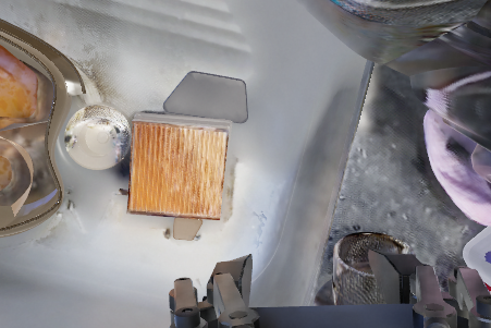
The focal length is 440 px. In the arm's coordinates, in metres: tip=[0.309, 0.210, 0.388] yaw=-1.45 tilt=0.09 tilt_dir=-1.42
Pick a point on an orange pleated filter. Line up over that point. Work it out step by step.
Orange pleated filter: pixel (173, 162)
Where the gripper would land: (269, 184)
Error right in the picture ≈ -0.107 m
Error up in the picture ≈ 0.035 m
Picture right, in the arm's axes = (cos(yaw), sin(yaw)) = (cos(-1.45), sin(-1.45)) = (0.121, -0.993)
Picture up, in the arm's axes = (-sin(yaw), cos(yaw)) = (0.993, 0.121)
Move = error right × picture right + error up × picture up = -0.107 × (0.121, -0.993) + 0.035 × (0.993, 0.121) = (0.022, 0.110) m
Goal = tip + move = (0.309, 0.210) + (0.022, 0.110) = (0.331, 0.320) m
Distance to move = √(0.022² + 0.110²) = 0.112 m
Already lined up (within 0.02 m)? 0.112 ≥ 0.02, so no
